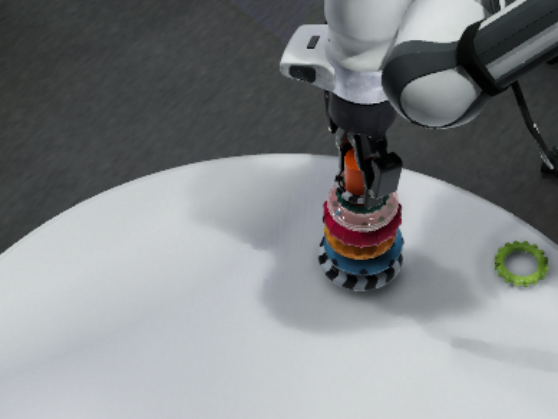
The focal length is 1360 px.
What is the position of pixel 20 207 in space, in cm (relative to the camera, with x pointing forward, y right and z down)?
(317.4, -59.8, -0.6)

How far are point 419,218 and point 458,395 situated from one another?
26.5cm

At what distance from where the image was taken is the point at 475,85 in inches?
49.42

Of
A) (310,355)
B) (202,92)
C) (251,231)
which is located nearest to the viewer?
(310,355)

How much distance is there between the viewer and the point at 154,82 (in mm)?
3421

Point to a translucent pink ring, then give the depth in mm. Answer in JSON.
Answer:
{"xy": [349, 220], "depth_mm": 1580}

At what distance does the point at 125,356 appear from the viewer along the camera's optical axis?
161.5 cm

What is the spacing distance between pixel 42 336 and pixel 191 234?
22.8cm

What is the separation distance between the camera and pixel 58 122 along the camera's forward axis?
3344 mm

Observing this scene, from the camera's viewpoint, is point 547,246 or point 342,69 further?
point 547,246

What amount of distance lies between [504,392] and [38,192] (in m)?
1.849

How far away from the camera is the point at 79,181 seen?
3.218 metres

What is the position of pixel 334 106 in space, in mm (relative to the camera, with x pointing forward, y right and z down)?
(1456, 60, -110)

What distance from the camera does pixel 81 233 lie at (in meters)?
1.738

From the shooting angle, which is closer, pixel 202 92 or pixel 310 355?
pixel 310 355

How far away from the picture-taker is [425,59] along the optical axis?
1253mm

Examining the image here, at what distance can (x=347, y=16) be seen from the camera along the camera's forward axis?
133.4 centimetres

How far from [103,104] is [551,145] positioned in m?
1.103
